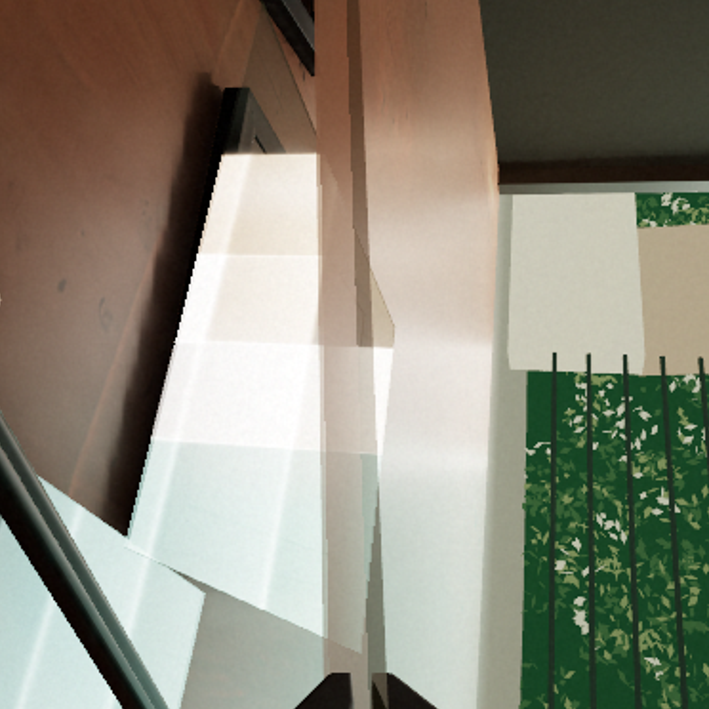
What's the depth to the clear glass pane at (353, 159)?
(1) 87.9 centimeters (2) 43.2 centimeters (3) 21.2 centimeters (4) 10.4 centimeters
(4)
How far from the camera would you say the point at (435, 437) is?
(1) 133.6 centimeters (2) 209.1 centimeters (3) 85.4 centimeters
(1)
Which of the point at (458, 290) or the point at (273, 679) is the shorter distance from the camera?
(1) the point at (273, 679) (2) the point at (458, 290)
(1)
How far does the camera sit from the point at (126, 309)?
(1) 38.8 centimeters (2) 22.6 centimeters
(1)
